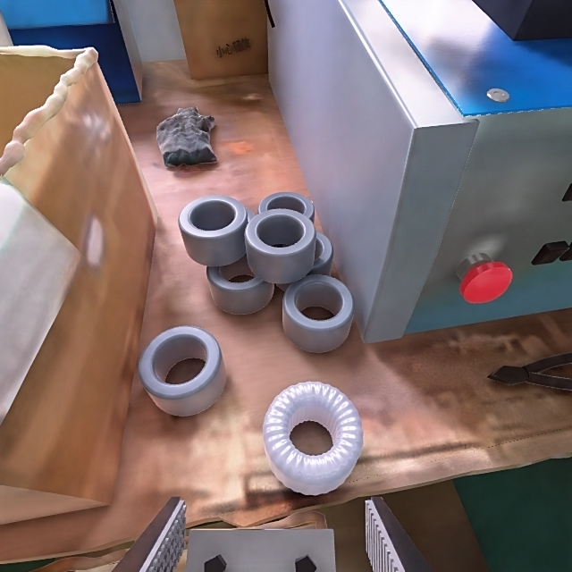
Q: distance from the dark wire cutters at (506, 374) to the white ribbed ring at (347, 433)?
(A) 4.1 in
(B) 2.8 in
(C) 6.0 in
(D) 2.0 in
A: C
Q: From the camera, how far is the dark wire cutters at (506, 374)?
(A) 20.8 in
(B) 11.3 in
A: B
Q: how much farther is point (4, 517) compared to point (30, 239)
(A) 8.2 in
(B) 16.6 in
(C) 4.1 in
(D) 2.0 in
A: D
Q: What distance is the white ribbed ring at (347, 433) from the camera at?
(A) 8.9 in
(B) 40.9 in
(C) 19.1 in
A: A
